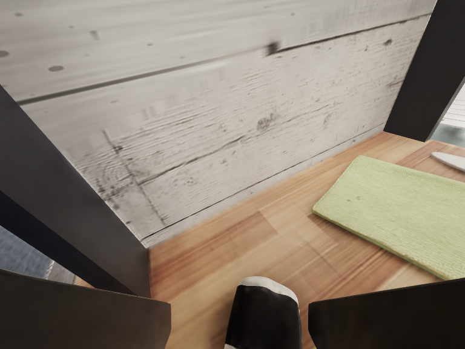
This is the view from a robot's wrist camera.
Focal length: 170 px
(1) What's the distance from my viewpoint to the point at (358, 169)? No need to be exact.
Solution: From where the picture was taken, the point at (358, 169) is about 17cm away.
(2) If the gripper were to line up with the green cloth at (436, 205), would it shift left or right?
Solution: Horizontally, the green cloth at (436, 205) is offset from the gripper to the right.
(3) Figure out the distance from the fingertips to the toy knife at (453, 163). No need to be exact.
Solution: The separation between the fingertips and the toy knife at (453, 163) measures 24cm.
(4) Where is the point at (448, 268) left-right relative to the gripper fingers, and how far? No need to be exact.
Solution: The left/right gap between the gripper fingers and the point at (448, 268) measures 12cm to the right.
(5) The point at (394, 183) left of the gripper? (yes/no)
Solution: no
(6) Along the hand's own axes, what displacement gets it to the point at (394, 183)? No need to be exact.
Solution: Measured from the fingertips in the gripper's frame, the point at (394, 183) lies 14cm to the right, 5cm up and 9cm forward.
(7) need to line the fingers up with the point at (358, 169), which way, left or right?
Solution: From the hand's current position, the point at (358, 169) is to the right.
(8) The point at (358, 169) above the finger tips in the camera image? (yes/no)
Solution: Yes.
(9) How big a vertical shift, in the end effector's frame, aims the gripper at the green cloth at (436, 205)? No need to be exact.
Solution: For the arm to point straight at the green cloth at (436, 205), its up/down shift in the gripper's own frame is 3cm up.
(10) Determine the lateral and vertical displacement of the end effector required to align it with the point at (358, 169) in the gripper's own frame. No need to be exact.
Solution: The alignment correction needed for the point at (358, 169) in the tool frame is 13cm to the right and 6cm up.
